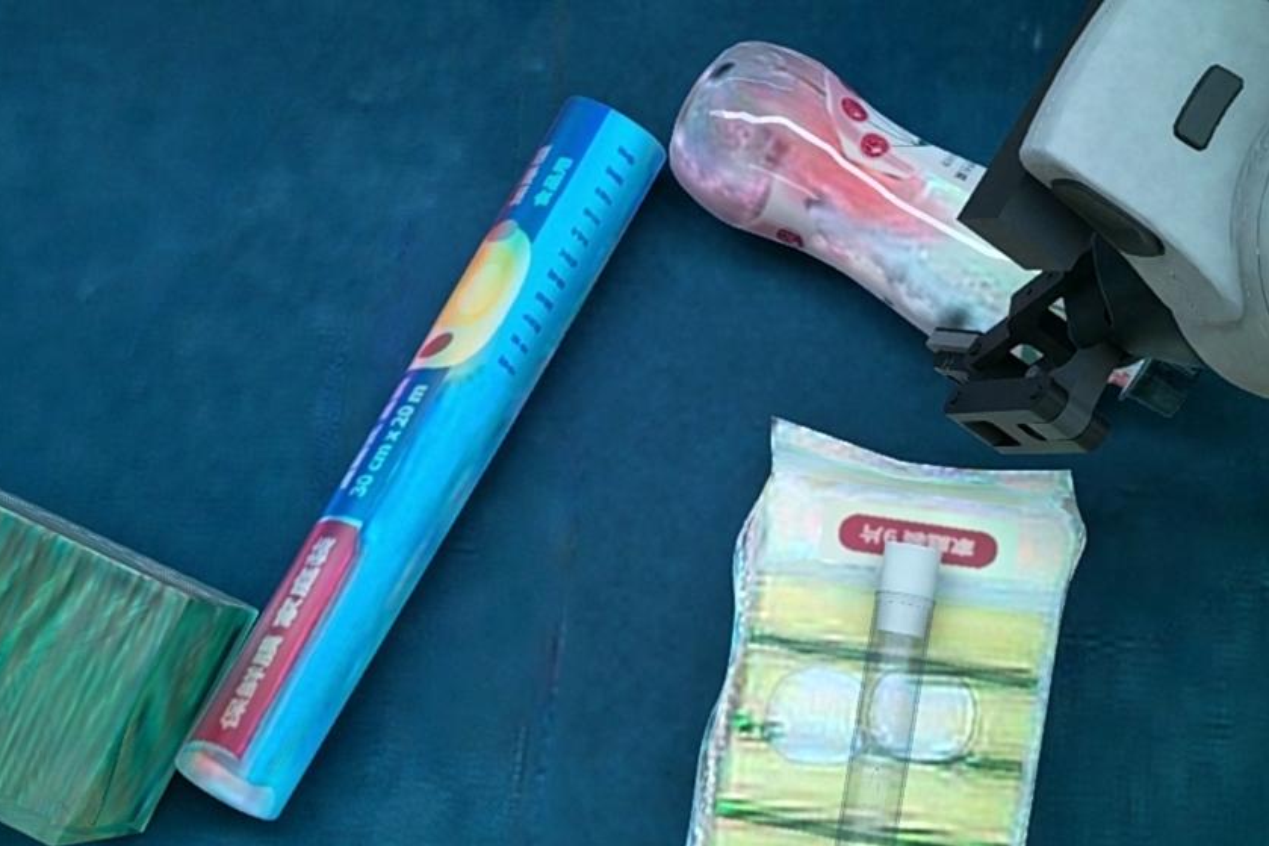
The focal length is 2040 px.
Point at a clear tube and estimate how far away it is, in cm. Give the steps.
Location: (885, 650)
Endpoints: (853, 729), (913, 739)
Size in pixels = √((913 - 853)² + (739 - 729)²) = 61 px
True size ≈ 2.0 cm
Distance = focal length · true size / size in pixels = 2040 · 2.0 / 61 = 66.9 cm
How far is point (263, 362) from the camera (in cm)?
82.0
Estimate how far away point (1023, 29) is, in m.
0.804
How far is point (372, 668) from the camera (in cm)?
79.7
